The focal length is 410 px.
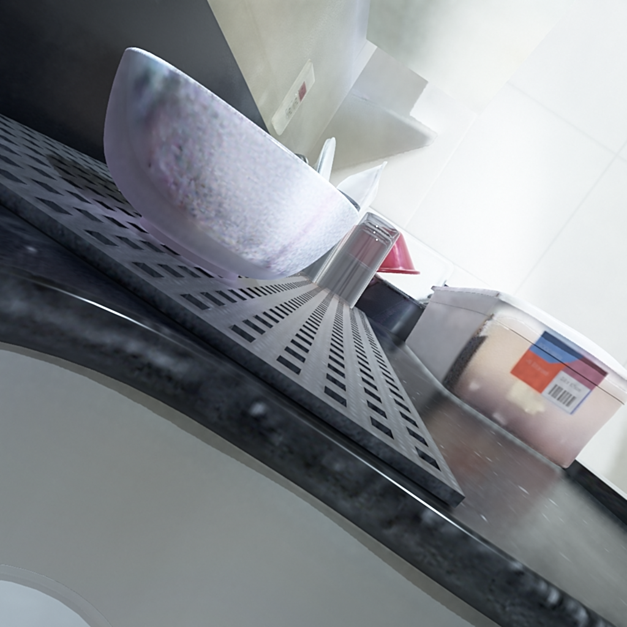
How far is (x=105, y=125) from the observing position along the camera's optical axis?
165mm

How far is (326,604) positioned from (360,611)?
0.010 meters

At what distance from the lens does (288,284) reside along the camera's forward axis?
0.383 metres

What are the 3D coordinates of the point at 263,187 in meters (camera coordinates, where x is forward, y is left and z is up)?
(0.148, 0.018, 0.046)

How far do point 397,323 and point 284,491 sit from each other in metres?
0.632

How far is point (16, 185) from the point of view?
12.4 cm

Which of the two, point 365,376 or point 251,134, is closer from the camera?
point 251,134

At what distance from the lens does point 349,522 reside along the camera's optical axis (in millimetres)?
116

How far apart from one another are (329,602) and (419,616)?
2.6 centimetres

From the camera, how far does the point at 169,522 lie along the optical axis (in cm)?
11.8

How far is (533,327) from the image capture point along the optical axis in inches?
14.97

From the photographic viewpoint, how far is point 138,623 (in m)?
0.120

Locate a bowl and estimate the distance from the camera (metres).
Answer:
(221, 180), 0.145 metres

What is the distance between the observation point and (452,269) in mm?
1047

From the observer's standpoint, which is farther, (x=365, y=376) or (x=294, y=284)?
(x=294, y=284)

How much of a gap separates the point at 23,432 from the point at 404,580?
0.112 m

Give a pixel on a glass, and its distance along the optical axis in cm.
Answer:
(353, 256), 55.2 cm

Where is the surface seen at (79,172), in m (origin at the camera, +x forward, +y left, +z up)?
(0.223, 0.129, 0.077)
